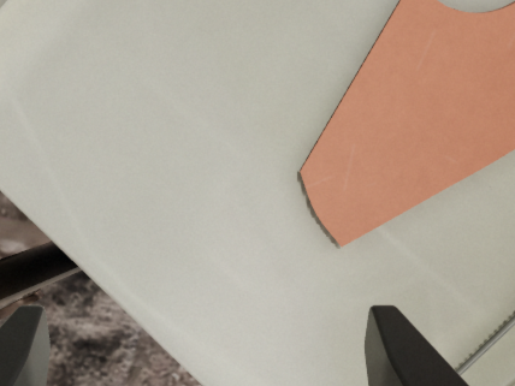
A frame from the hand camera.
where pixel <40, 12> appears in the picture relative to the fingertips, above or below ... above
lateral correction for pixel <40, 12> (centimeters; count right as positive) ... -5.1
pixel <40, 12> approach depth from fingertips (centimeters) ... 14.3
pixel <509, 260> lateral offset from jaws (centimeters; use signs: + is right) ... 9.7
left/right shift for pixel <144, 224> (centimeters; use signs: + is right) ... -2.0
